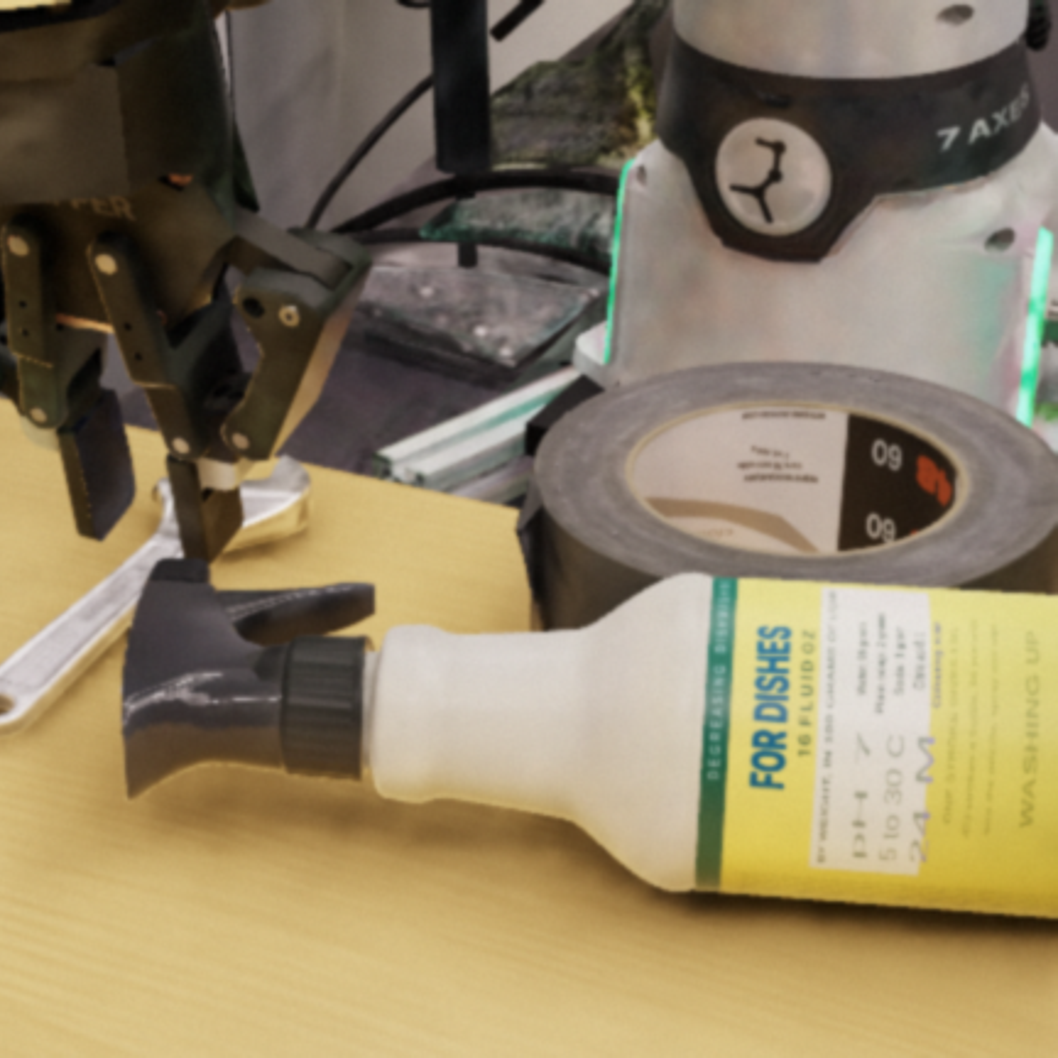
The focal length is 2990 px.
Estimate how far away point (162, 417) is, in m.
0.741
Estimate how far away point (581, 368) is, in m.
1.064
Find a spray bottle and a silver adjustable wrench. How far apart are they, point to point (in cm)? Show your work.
Spray bottle: at (775, 745), depth ~ 61.7 cm
Silver adjustable wrench: at (50, 655), depth ~ 75.6 cm
Offset across the image ~ 15.3 cm
Depth offset = 75.6 - 61.7 = 13.9 cm
Total distance = sqrt(offset across the image**2 + depth offset**2) = sqrt(15.3**2 + 13.9**2) = 20.7 cm
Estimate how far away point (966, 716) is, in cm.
61.1
